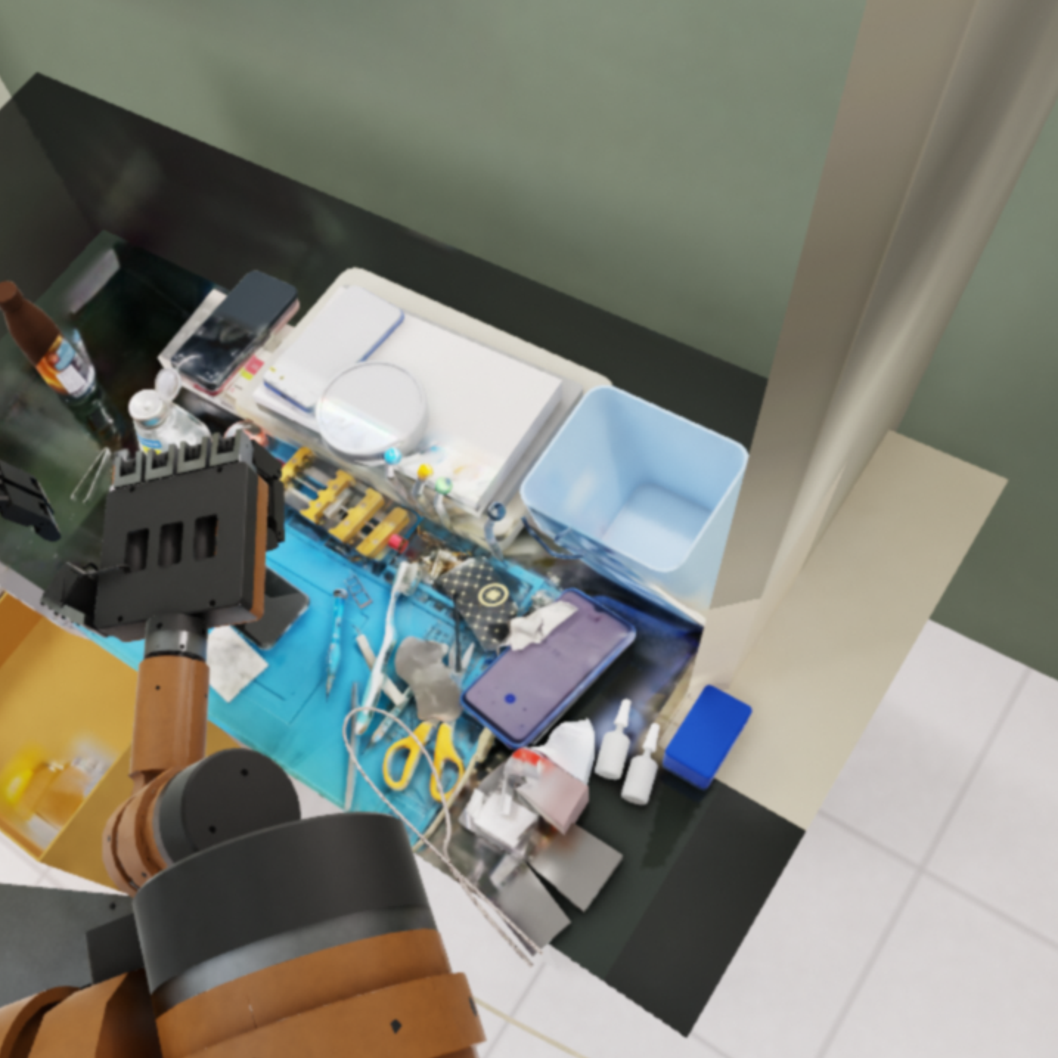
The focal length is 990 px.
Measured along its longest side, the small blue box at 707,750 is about 9 cm.
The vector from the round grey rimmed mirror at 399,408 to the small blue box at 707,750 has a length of 43 cm.
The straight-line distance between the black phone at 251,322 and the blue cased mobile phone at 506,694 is 52 cm.
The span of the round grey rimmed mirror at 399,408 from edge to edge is 11 cm.
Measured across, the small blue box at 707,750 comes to 5 cm.
